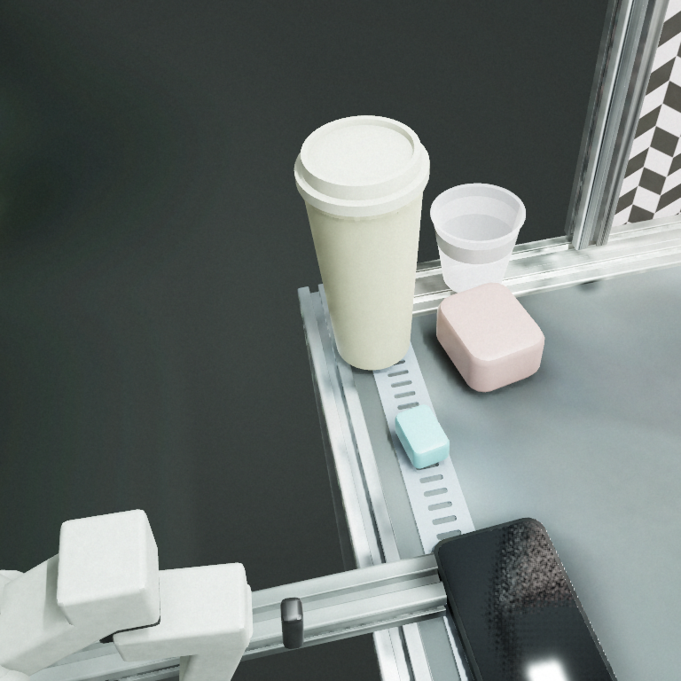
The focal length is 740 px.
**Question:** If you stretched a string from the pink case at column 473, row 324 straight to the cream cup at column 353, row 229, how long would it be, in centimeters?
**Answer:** 14.2 centimetres.

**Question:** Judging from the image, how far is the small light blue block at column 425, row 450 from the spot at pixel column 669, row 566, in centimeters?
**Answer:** 17.1 centimetres.

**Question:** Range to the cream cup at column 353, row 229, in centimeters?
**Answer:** 46.5 centimetres.

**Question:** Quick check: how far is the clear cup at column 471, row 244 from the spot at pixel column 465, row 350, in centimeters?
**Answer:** 8.9 centimetres.

